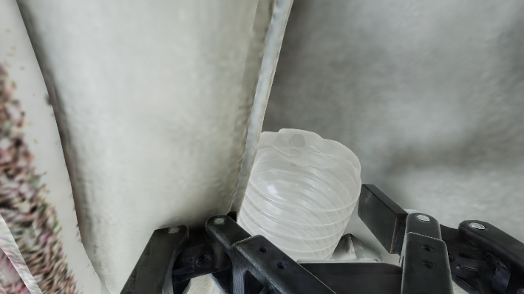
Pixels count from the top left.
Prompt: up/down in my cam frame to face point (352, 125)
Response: Up.

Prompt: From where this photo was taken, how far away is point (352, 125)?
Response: 173 mm.

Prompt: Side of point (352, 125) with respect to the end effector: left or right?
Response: Right.

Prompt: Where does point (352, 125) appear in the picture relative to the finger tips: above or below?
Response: Above.

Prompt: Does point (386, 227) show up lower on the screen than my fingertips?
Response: Yes.

